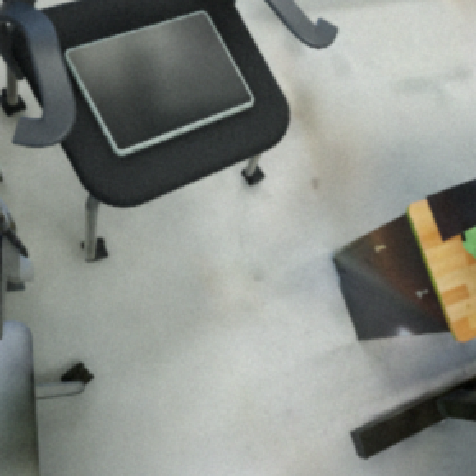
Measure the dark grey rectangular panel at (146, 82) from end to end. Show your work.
True size ≈ 29.8 cm
Opposite edges: (88, 105), (228, 52)
Apparent size = √((228 - 88)² + (105 - 52)²) = 150 px
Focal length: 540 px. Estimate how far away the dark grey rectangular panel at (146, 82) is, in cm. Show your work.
Depth = focal length · true size / apparent size = 540 · 29.8 / 150 = 107.3 cm
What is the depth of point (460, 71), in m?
1.966
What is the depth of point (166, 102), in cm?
104.7
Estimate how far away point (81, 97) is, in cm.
100.9
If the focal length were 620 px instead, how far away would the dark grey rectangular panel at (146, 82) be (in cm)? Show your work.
Depth = focal length · true size / apparent size = 620 · 29.8 / 150 = 123.2 cm
